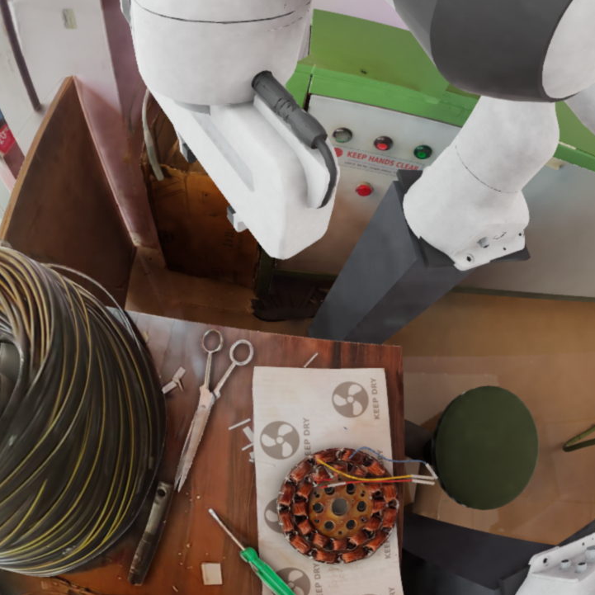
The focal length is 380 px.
Work out how far the black-yellow cable coil at (94, 465) is from the camera's viewpoint. In cm, please.
Answer:
About 30.3 cm
Would you say the spot at (402, 265) is behind the spot at (200, 528), depth-wise, from the camera's view? Yes or no?
Answer:
Yes
Tell me if the dark grey metal bar at (146, 556) is nearer to the camera than 20 cm. Yes or no?
Answer:
No
What's the range from the camera to the spot at (575, 358) (cm)?
Answer:
About 140.2 cm
